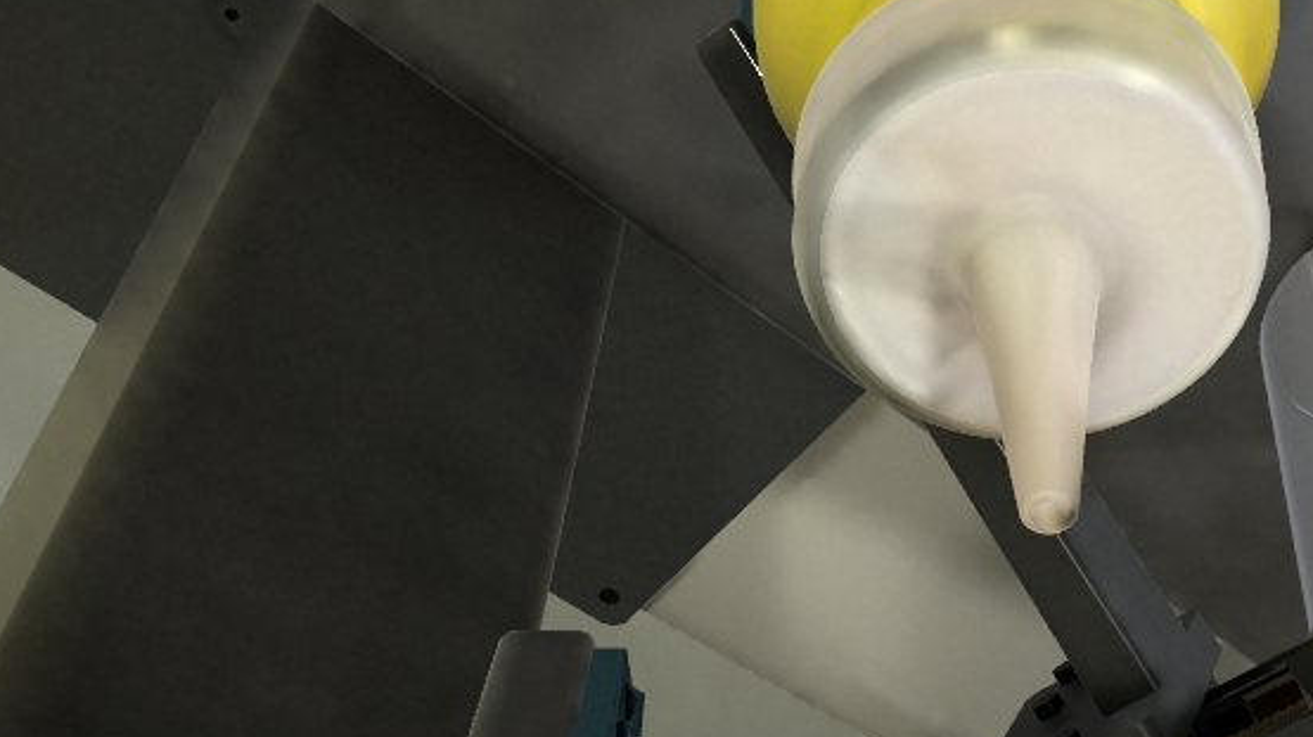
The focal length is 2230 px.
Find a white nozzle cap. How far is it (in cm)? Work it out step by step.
Position in the image: (1010, 193)
Opposite edges: (865, 386), (1192, 16)
Span in pixels = √((1192 - 865)² + (386 - 16)²) = 494 px
Real span ≈ 4.3 cm
Depth = focal length · real span / span in pixels = 2230 · 4.3 / 494 = 19.4 cm
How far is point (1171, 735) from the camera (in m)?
0.25
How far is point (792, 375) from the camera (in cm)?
116.1
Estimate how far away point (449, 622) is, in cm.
63.1
